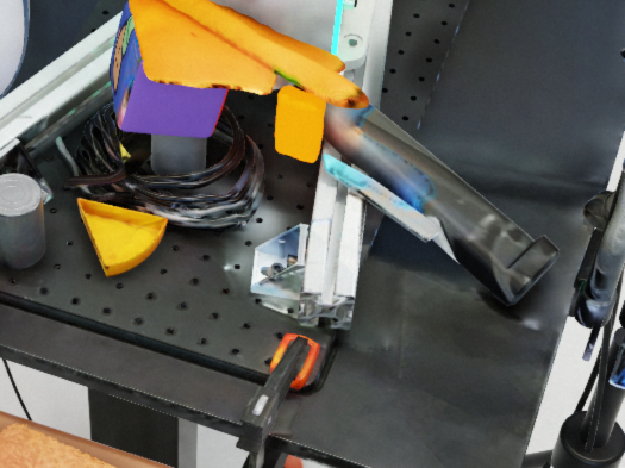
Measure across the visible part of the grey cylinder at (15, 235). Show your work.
Physical size ≈ 7.4 cm
Opposite edges: (11, 173), (18, 270)
Size in the image = √((18 - 11)² + (270 - 173)²) = 97 px
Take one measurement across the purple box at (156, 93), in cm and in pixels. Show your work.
Physical size ≈ 9.6 cm
Opposite edges: (111, 50), (204, 138)
Size in the image = √((204 - 111)² + (138 - 50)²) = 128 px
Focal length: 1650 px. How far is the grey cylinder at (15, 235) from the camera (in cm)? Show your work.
Depth = focal length · physical size / size in the image = 1650 · 7.4 / 97 = 125.9 cm
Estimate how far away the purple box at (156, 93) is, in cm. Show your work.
Depth = focal length · physical size / size in the image = 1650 · 9.6 / 128 = 123.8 cm
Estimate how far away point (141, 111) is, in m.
1.22
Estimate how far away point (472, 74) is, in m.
1.43
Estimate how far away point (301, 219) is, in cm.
129.1
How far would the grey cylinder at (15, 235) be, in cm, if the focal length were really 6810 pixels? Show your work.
Depth = focal length · physical size / size in the image = 6810 · 7.4 / 97 = 519.5 cm
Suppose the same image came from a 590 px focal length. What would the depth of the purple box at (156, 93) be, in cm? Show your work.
Depth = focal length · physical size / size in the image = 590 · 9.6 / 128 = 44.2 cm
